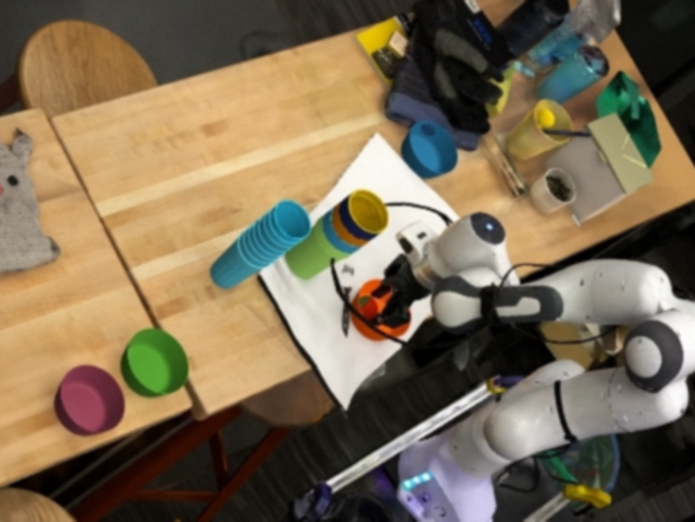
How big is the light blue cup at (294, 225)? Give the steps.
Actual span ~ 7.6 cm
Opposite edges: (275, 206), (306, 237)
Span in pixels = sqrt((306 - 275)**2 + (237 - 206)**2) = 44 px
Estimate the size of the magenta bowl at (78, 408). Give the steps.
Actual span ~ 12.3 cm
Opposite edges: (53, 400), (124, 400)
Span in pixels = 124 - 53 = 71 px
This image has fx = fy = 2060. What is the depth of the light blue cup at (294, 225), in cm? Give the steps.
Depth = focal length * actual span / span in pixels = 2060 * 7.6 / 44 = 355.8 cm
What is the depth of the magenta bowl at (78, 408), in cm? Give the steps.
Depth = focal length * actual span / span in pixels = 2060 * 12.3 / 71 = 356.9 cm
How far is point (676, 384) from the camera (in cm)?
338.3
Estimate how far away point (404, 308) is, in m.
3.734
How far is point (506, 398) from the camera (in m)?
3.552
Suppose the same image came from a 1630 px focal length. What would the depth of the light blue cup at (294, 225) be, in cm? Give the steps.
Depth = focal length * actual span / span in pixels = 1630 * 7.6 / 44 = 281.5 cm
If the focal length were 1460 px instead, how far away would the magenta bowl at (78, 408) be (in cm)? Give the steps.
Depth = focal length * actual span / span in pixels = 1460 * 12.3 / 71 = 252.9 cm
